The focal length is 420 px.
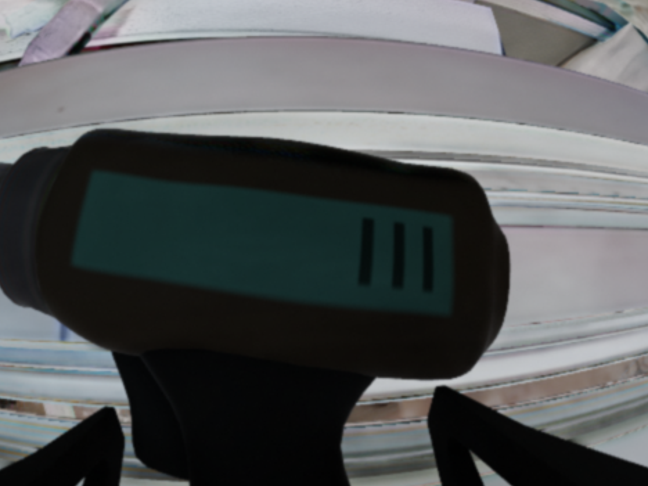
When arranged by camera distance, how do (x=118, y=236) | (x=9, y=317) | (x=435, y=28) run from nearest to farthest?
1. (x=118, y=236)
2. (x=9, y=317)
3. (x=435, y=28)

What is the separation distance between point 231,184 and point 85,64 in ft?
0.36

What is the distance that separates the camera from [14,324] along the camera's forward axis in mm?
116

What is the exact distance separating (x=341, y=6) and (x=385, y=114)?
23.4 centimetres

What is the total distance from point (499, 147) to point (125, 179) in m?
0.15

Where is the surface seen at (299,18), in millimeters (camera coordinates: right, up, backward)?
(-16, 186, -310)

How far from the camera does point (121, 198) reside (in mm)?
81

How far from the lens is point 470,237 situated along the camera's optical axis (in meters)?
0.09

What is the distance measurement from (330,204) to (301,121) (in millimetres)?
71

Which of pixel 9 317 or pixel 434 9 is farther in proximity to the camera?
pixel 434 9

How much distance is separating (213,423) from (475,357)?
58 mm

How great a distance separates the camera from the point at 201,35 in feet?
0.97

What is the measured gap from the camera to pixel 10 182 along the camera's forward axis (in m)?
0.08

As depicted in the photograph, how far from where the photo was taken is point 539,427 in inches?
6.18

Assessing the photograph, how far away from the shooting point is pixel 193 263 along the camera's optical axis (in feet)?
0.26

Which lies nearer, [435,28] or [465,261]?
[465,261]

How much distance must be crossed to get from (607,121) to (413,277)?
16.6cm

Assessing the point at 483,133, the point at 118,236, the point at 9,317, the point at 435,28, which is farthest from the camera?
the point at 435,28

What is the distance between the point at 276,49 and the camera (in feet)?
0.49

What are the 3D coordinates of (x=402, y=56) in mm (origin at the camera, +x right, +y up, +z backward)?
(33, 76, -157)

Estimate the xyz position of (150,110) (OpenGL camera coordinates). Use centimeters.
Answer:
(-6.0, 4.8, -13.2)

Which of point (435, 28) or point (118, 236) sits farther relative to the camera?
point (435, 28)

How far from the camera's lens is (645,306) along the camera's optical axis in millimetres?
157
